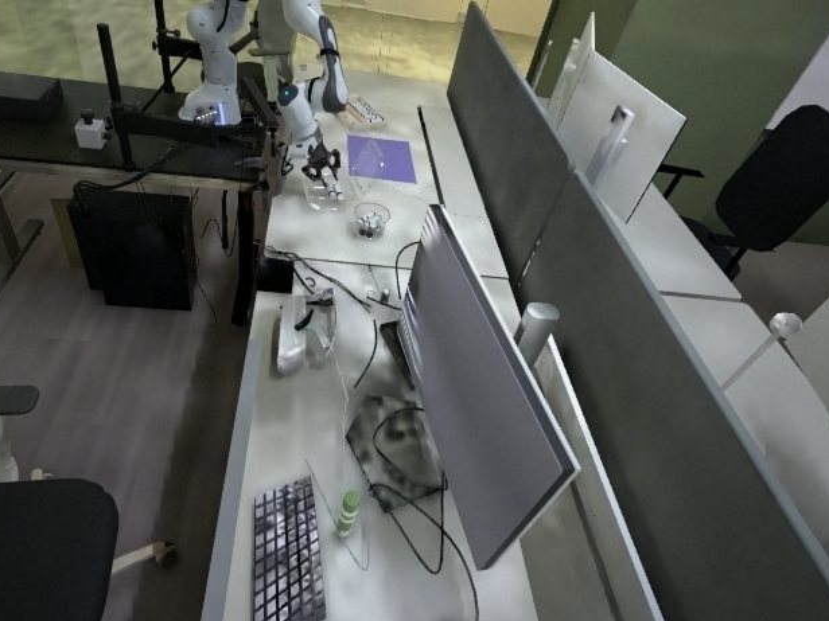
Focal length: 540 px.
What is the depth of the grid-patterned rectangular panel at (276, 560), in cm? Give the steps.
Physical span ≈ 11.5 cm
Edge pixels: (254, 560), (319, 560)
Apparent span = 319 - 254 = 65 px
Distance from the camera = focal length × physical span / apparent span = 540 × 11.5 / 65 = 95.5 cm
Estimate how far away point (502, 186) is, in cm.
190.7
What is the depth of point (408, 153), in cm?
218.4
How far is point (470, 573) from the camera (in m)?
0.989
